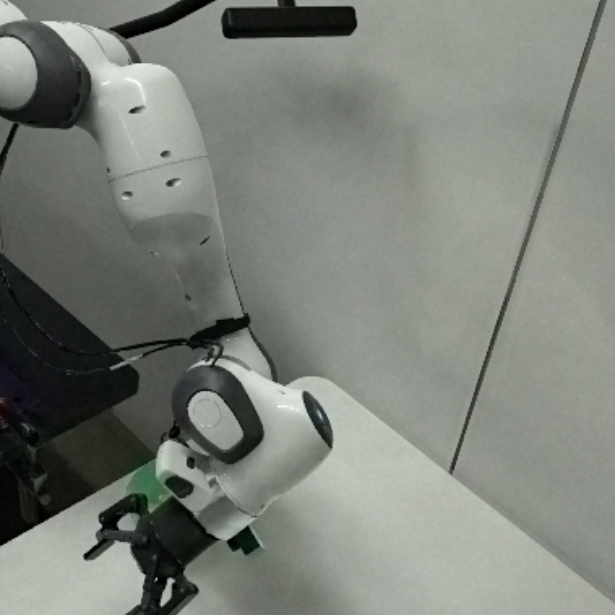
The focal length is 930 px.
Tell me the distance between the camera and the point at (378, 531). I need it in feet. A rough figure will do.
5 ft.
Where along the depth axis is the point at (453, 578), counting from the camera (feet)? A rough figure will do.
4 ft.
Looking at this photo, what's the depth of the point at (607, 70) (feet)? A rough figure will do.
4 ft.
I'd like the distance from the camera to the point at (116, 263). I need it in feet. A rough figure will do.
7 ft.
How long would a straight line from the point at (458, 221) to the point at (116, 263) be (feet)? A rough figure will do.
3 ft.
